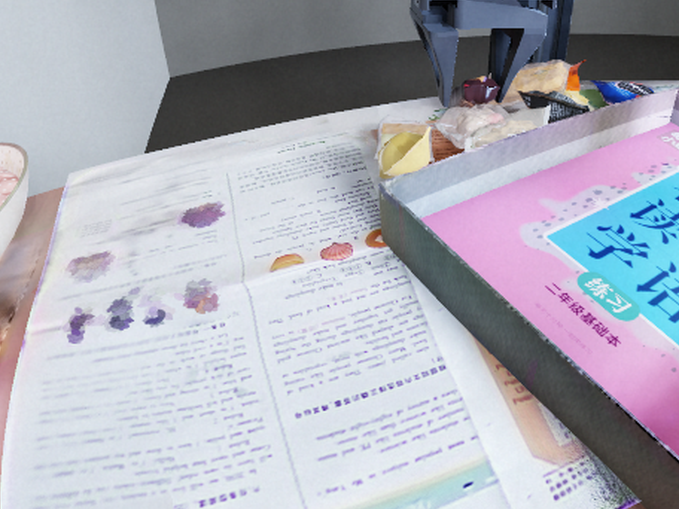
Farther one, the spot at (563, 212) or the cardboard box lid near (545, 371)?
A: the spot at (563, 212)
B: the cardboard box lid near (545, 371)
Answer: A
From where this photo was taken, how far away is the spot at (587, 442)?
A: 16.6 inches
B: 8.1 inches
Answer: B
What's the camera depth reading for the spot at (477, 247)?
A: 8.2 inches
B: 25.2 inches
C: 11.9 inches
D: 17.3 inches
Answer: C
